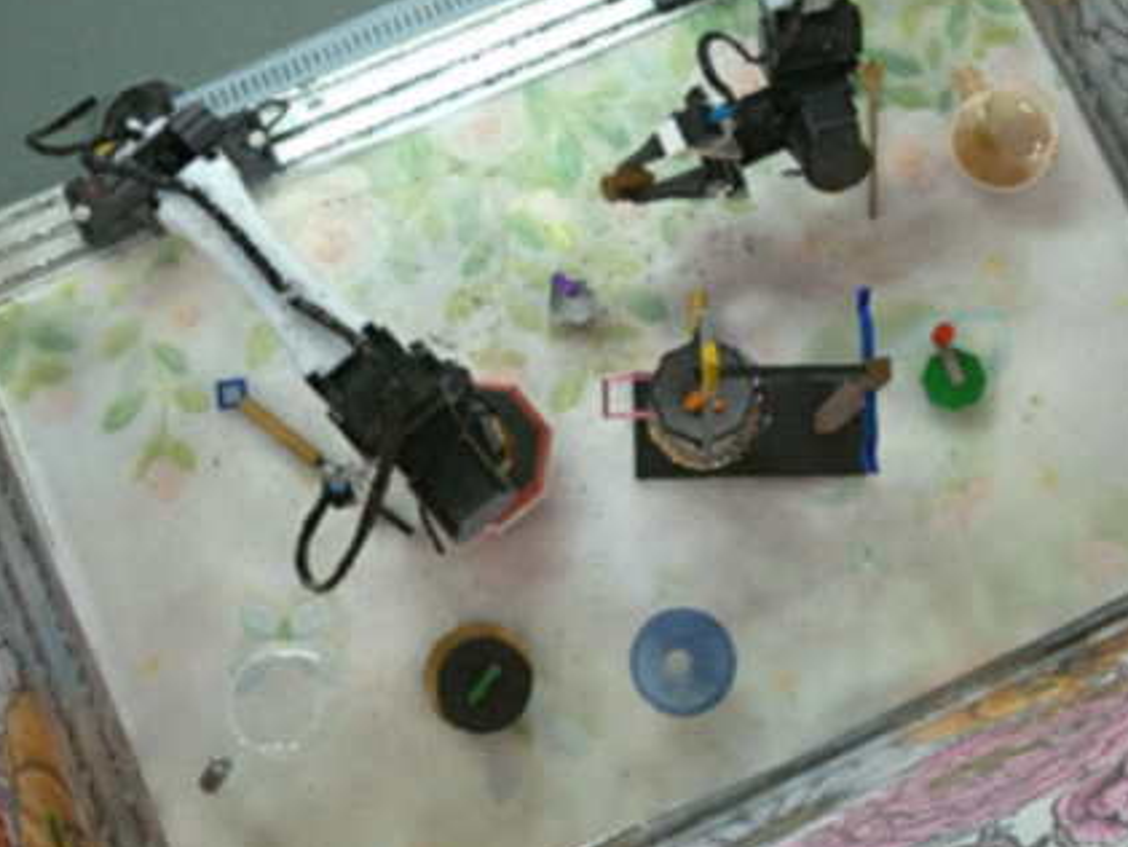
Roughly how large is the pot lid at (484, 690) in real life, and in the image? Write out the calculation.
True size ~ 8.8 cm
Edge pixels: (484, 635), (484, 733)
Apparent size = 733 - 635 = 98 px
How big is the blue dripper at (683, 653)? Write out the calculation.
True size ~ 9.6 cm
Edge pixels: (683, 609), (683, 717)
Apparent size = 717 - 609 = 108 px
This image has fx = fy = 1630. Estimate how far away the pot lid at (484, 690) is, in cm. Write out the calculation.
Depth = focal length * true size / apparent size = 1630 * 8.8 / 98 = 146.4 cm
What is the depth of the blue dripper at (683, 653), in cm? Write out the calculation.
Depth = focal length * true size / apparent size = 1630 * 9.6 / 108 = 144.9 cm
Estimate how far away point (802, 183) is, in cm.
163.4
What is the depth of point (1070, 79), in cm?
171.8
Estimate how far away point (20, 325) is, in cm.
158.5
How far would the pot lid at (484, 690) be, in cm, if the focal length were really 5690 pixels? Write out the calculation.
Depth = focal length * true size / apparent size = 5690 * 8.8 / 98 = 510.9 cm
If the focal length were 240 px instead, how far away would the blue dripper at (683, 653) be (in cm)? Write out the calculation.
Depth = focal length * true size / apparent size = 240 * 9.6 / 108 = 21.3 cm
